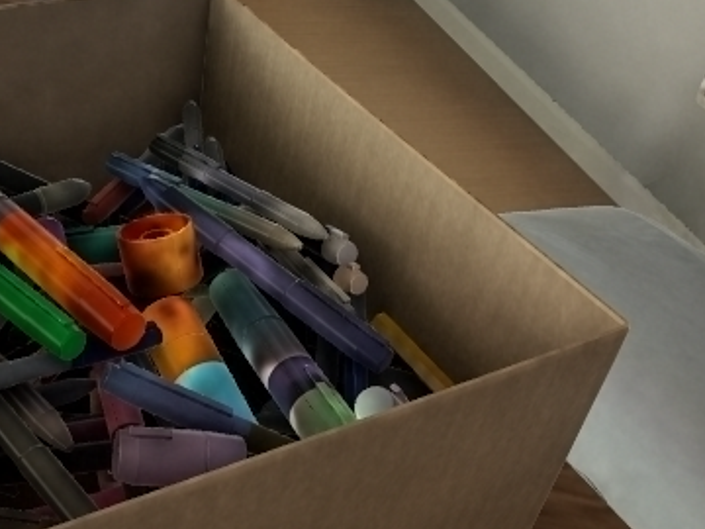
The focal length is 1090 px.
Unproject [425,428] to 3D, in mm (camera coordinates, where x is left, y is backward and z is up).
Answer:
(-18, -278, -41)

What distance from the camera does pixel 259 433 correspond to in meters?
0.314

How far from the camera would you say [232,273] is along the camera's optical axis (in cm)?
37.6

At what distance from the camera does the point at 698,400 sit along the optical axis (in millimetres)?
817

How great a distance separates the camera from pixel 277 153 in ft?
1.435

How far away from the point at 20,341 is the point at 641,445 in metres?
0.542

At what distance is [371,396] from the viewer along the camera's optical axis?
0.294 metres

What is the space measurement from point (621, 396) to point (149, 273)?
53.8 cm

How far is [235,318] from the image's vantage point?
14.10 inches

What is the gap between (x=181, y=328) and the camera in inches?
13.59

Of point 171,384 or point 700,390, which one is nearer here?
point 171,384

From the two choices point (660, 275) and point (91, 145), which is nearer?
point (91, 145)

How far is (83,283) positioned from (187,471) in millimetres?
69

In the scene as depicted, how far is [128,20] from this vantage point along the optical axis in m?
0.434

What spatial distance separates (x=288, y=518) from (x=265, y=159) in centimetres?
20.9

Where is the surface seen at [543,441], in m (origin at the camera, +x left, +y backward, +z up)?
(-0.054, -0.324, -0.051)

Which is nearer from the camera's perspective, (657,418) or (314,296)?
(314,296)

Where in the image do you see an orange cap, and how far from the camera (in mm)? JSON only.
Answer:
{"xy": [153, 245], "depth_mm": 346}
